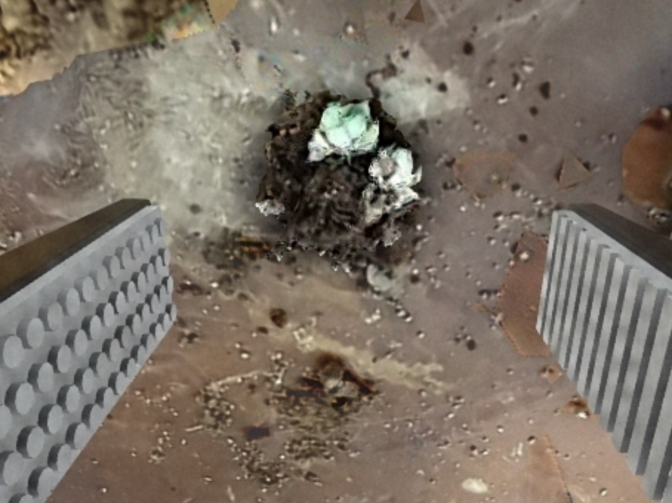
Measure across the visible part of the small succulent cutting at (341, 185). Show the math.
Real size ~ 4.7 cm
Opposite edges: (332, 257), (352, 99)
Size in the image = sqrt((352 - 332)**2 + (257 - 99)**2) = 159 px
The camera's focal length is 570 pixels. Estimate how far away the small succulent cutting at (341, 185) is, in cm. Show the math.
Distance = focal length * real size / size in the image = 570 * 4.7 / 159 = 16.8 cm
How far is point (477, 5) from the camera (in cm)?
16.0
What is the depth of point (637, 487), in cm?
23.5
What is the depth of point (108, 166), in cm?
18.0
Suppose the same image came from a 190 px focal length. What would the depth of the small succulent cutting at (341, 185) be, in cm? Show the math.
Distance = focal length * real size / size in the image = 190 * 4.7 / 159 = 5.6 cm
